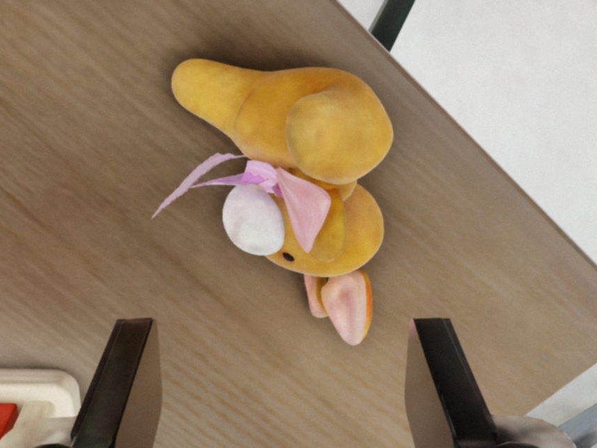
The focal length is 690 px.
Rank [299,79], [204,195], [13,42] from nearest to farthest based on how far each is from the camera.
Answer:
1. [299,79]
2. [13,42]
3. [204,195]

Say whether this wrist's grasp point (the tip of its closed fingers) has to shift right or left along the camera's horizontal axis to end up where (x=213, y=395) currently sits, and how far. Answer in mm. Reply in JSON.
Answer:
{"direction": "left", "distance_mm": 24}

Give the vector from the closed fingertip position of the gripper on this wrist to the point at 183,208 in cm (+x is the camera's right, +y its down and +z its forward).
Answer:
(-2.9, -3.0, 5.5)

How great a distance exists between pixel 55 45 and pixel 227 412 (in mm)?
126

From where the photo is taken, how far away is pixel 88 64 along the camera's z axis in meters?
0.177

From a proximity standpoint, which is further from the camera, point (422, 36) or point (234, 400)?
point (422, 36)

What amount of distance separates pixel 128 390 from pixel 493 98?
879mm

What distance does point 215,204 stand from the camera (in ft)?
0.641

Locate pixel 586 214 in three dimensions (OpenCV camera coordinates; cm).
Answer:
(41.0, -1.3, 99.8)

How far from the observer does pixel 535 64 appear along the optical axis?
90.4 centimetres

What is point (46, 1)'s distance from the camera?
0.170m

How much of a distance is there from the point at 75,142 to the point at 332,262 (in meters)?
0.078

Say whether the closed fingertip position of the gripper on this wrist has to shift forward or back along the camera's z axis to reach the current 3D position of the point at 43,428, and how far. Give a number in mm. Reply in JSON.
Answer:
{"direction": "back", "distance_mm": 34}

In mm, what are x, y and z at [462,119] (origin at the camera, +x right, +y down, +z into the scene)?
(219, -140, 930)

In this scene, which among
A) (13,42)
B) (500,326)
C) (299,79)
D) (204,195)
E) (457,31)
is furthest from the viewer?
(457,31)

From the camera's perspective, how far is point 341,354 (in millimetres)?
219

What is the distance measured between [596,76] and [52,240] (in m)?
0.873

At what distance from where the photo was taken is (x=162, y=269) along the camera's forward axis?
204mm

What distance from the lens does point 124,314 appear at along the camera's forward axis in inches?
8.26

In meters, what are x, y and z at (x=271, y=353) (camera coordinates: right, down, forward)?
(-0.009, 0.041, 0.218)

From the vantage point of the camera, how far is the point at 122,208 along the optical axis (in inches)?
7.67

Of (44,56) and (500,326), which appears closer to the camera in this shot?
(44,56)

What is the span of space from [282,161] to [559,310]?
10.9 cm

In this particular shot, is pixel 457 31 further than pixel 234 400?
Yes

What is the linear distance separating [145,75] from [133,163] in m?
0.025

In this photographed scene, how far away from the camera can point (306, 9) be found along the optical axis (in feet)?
0.570

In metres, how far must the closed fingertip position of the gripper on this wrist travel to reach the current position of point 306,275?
0.058
